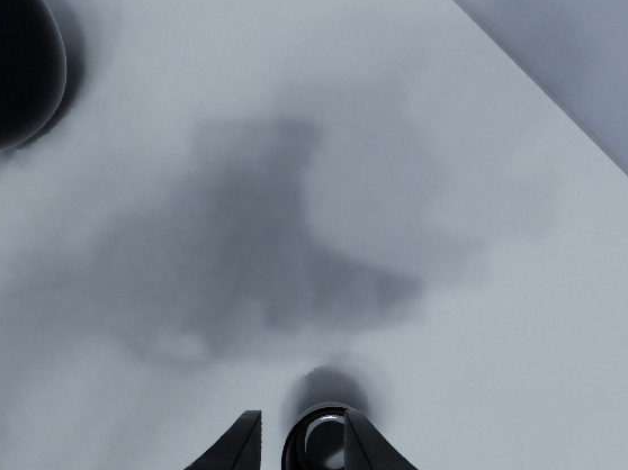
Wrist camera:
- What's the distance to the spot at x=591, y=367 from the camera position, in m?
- The estimated depth of the spot at x=591, y=367 from the camera is 0.183 m.
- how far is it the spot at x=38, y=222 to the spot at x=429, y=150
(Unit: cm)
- The actual distance between the spot at x=38, y=222 and the spot at x=429, y=150 is close to 26.5 cm.
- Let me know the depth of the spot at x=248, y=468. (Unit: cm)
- In this image, the depth of the spot at x=248, y=468 is roughly 8.3 cm.
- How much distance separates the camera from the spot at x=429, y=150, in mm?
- The spot at x=429, y=150 sits 221 mm from the camera.
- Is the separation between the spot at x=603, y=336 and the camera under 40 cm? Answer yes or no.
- yes
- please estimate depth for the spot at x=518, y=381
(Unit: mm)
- The z-distance from the camera to the spot at x=518, y=381 is 179 mm.
